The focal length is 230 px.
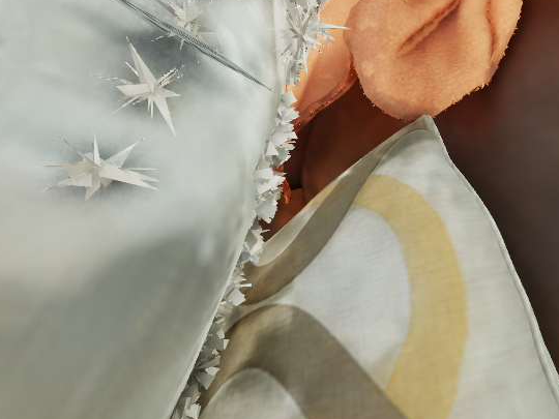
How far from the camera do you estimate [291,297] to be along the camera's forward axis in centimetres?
9.8

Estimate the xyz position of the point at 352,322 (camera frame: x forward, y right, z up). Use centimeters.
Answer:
(7.9, 2.6, -3.7)

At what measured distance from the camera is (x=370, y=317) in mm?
77

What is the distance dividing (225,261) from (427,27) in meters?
0.18

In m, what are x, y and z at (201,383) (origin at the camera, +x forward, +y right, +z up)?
(0.090, -0.022, -0.056)

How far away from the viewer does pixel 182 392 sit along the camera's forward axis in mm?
85

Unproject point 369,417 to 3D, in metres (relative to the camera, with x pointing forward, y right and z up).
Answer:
(0.068, 0.027, -0.058)

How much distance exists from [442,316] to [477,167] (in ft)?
0.35

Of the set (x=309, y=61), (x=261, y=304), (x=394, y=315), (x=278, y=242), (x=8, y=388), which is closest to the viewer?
(x=8, y=388)

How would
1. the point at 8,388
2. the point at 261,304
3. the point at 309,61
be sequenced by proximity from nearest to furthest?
the point at 8,388 < the point at 261,304 < the point at 309,61

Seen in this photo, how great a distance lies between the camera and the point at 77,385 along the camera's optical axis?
45 millimetres

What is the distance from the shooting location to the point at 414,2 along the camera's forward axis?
4.69 inches

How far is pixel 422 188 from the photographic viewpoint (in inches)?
3.47

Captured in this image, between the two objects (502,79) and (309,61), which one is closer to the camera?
(502,79)

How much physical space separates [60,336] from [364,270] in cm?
7.5

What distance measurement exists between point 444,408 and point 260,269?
88 millimetres

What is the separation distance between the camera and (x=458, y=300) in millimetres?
70

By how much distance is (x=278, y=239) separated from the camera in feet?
0.45

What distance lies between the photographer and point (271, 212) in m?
0.08

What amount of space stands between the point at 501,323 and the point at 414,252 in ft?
0.11

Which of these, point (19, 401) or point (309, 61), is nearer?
point (19, 401)

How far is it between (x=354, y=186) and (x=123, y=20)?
0.10 meters

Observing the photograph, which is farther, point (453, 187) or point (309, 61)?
point (309, 61)
